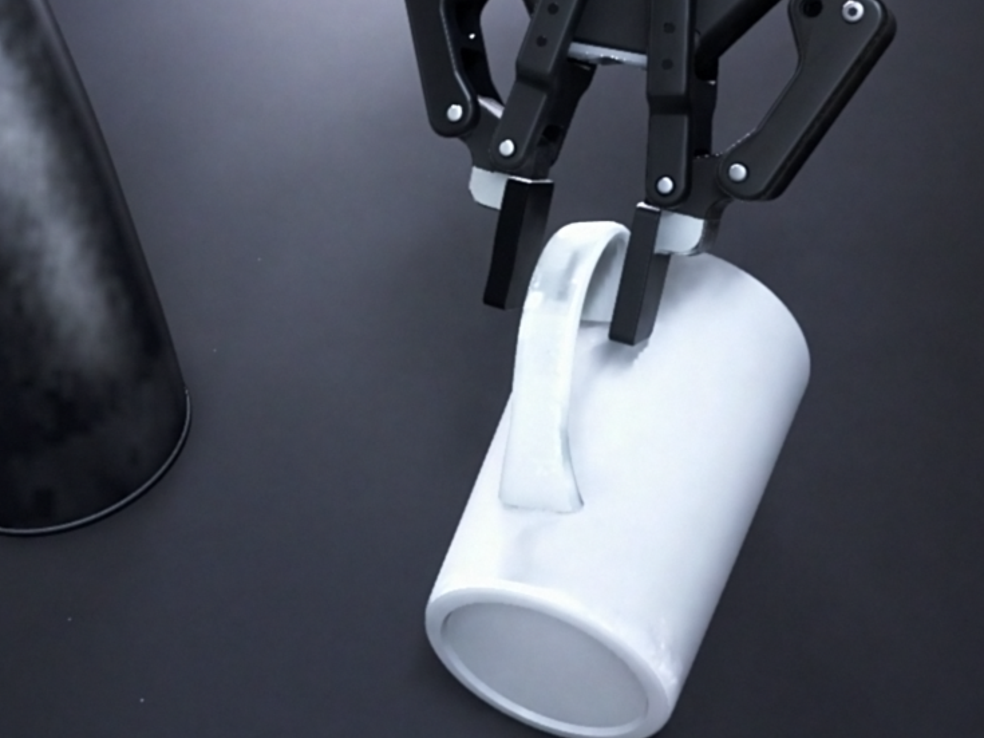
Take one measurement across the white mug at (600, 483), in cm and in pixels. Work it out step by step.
Actual size ~ 7.4 cm
Endpoints: (490, 447), (746, 531)
Size in pixels = sqrt((746 - 490)**2 + (531 - 447)**2) = 269 px
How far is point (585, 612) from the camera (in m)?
0.353
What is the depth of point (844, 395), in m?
0.487
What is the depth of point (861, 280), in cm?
53.0
